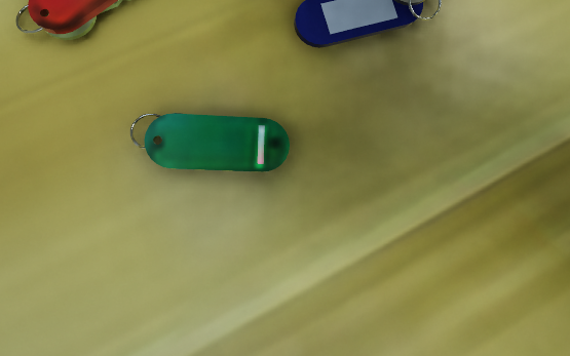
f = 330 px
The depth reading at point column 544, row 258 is 0.164 metres.
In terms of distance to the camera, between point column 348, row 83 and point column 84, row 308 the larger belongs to point column 348, row 83.
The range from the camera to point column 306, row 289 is 0.144 metres.
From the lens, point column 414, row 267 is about 0.153 metres away.
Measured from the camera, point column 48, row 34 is 0.126 metres away.
